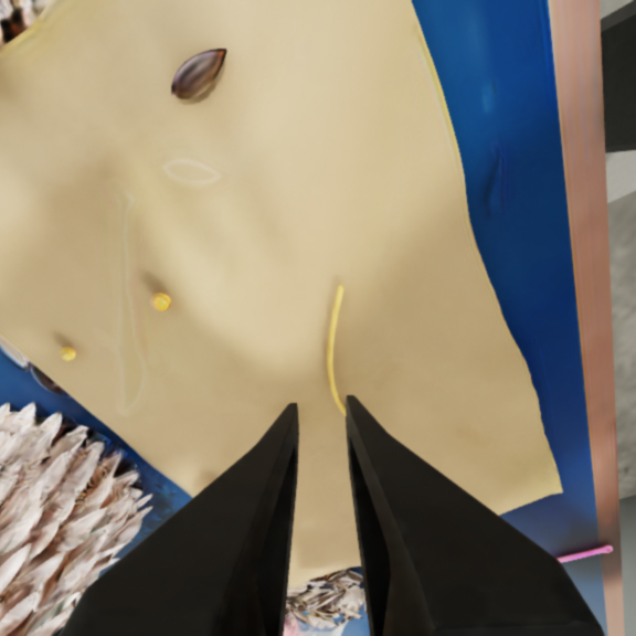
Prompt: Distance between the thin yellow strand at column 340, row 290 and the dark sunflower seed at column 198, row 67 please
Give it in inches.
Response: 3.4 in

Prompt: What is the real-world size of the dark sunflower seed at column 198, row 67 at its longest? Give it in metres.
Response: 0.021 m

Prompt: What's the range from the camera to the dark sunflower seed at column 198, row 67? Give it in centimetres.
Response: 9.0 cm

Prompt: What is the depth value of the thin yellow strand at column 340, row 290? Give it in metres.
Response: 0.122 m

